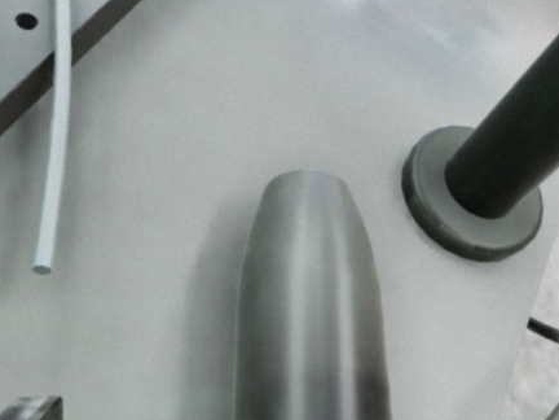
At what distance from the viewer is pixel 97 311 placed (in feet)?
0.666

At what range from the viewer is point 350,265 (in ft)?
0.619

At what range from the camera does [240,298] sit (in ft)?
0.638

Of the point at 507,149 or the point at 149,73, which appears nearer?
the point at 507,149

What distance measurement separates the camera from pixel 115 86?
24.3cm

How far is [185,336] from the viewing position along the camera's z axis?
0.679ft

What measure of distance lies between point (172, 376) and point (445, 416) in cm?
8.0

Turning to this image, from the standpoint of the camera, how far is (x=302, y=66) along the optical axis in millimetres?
274

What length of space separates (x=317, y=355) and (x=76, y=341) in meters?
0.066

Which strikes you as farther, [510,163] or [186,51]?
[186,51]

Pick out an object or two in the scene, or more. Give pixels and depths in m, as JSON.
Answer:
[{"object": "dark gray cylinder", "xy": [316, 302], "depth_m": 0.180}]

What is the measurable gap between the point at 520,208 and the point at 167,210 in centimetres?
11.9

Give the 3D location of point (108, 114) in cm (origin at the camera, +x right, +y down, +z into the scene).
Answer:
(-5.3, -3.0, 23.7)

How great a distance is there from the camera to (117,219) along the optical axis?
21.9 centimetres

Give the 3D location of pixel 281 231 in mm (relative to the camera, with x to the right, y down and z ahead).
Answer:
(0, 5, 194)

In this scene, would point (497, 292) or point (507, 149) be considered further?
point (497, 292)

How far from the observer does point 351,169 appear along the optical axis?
0.840 feet

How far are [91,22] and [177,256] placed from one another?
0.257 feet
